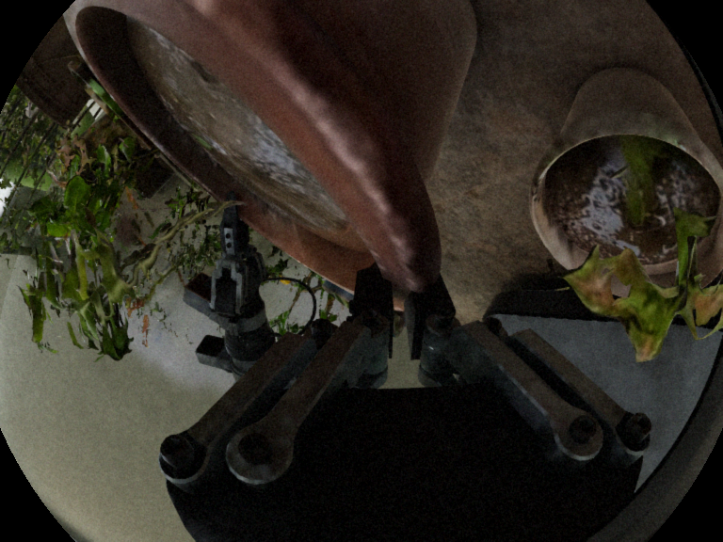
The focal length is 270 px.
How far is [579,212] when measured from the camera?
0.136 metres

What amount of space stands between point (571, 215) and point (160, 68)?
0.913 feet

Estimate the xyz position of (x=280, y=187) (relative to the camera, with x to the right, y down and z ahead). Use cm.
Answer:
(-5.4, -5.5, 17.0)

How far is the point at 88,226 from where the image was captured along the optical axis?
0.218 metres

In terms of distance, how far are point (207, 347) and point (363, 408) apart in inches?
14.70

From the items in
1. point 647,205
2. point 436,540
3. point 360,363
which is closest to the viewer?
point 436,540

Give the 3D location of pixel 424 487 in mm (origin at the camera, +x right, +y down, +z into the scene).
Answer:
(10, 33, 32)

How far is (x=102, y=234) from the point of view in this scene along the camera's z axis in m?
0.132

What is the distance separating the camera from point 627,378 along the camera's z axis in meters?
0.159

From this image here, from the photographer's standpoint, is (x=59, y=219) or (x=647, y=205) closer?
(x=647, y=205)

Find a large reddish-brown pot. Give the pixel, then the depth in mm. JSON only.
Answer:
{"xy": [331, 88], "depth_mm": 33}

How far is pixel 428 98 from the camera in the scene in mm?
86

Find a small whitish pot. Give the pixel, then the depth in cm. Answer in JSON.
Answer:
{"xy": [643, 165], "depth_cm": 7.6}

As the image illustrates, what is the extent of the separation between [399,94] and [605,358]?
12.47 inches

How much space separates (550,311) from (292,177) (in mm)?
363

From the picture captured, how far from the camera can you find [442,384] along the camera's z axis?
71 millimetres

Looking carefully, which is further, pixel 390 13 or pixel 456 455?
pixel 390 13

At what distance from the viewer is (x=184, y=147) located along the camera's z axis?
0.198 m

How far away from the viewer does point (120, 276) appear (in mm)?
145
